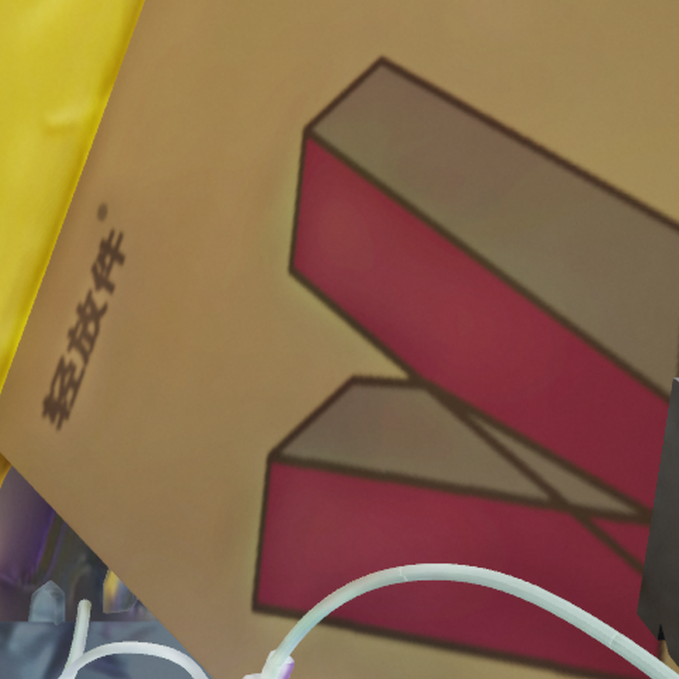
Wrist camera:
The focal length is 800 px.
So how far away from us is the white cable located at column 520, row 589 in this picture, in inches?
6.8 in
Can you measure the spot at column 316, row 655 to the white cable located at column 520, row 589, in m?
0.078 m
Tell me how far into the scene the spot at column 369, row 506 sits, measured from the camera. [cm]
22.4 cm
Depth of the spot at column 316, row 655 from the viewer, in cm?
22.5 cm
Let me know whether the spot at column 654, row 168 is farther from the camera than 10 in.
no
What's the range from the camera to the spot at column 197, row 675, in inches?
11.3 in
